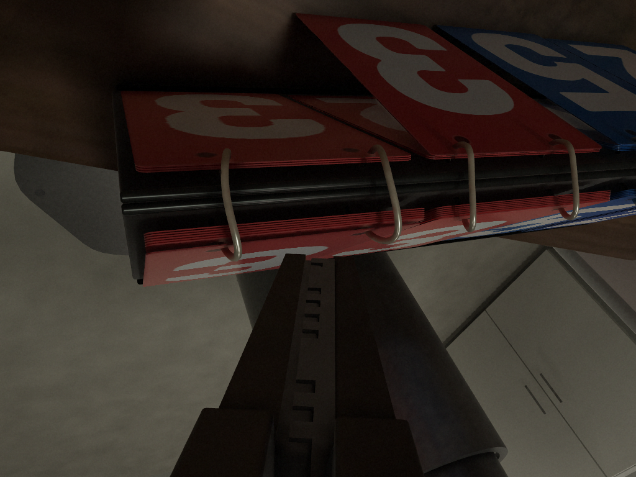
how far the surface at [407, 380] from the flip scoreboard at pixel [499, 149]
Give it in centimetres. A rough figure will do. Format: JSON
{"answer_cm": 21}
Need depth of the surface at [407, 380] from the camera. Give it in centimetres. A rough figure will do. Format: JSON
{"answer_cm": 32}
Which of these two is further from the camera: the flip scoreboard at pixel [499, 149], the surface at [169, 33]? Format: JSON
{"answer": "surface at [169, 33]"}
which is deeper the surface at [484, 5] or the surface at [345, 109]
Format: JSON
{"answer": "surface at [484, 5]"}
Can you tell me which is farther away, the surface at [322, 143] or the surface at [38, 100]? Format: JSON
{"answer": "surface at [38, 100]"}
